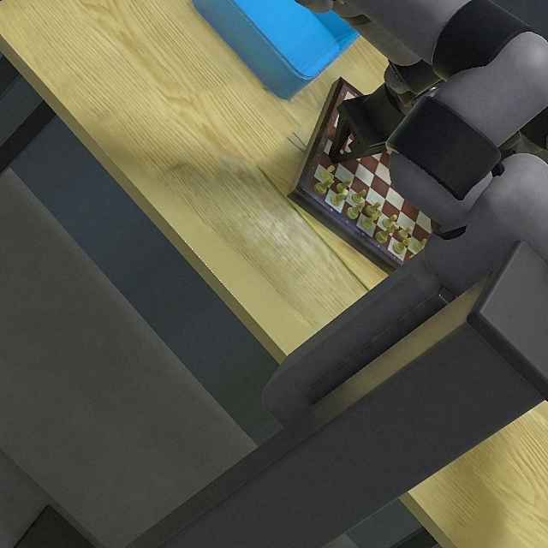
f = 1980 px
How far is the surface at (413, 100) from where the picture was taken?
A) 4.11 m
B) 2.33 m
B

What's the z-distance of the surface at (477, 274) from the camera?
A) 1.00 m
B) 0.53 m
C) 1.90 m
C

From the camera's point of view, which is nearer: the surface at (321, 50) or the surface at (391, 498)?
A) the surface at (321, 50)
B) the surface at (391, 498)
B

